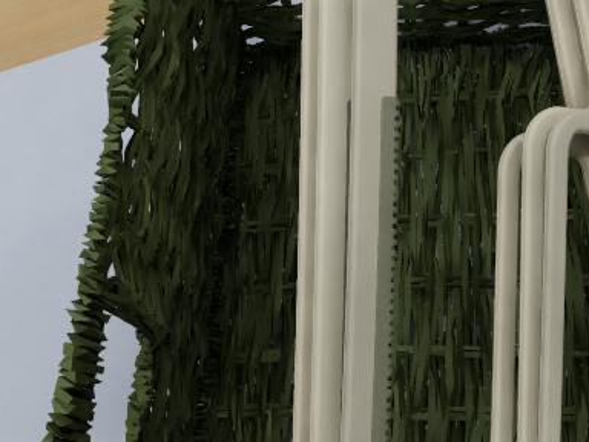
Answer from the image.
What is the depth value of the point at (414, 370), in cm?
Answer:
25.6cm
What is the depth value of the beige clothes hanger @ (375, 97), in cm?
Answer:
15.7cm
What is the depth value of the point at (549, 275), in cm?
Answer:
17.4cm
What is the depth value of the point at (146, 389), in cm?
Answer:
20.4cm
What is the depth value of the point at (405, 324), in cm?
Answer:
26.4cm
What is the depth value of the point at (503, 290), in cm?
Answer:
18.4cm
